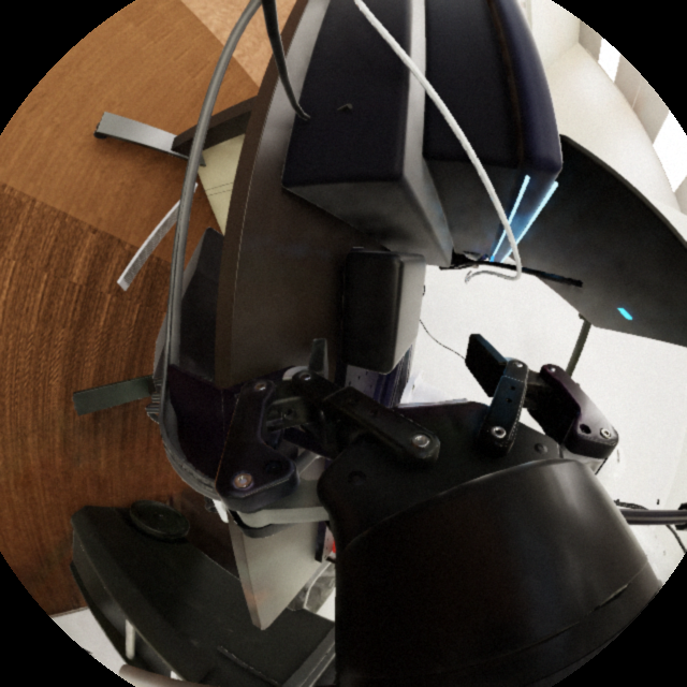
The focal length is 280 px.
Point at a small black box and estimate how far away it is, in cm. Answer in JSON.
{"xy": [386, 297], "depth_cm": 20.7}
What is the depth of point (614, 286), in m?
0.188
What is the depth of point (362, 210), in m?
0.188
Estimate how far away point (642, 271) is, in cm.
12.4
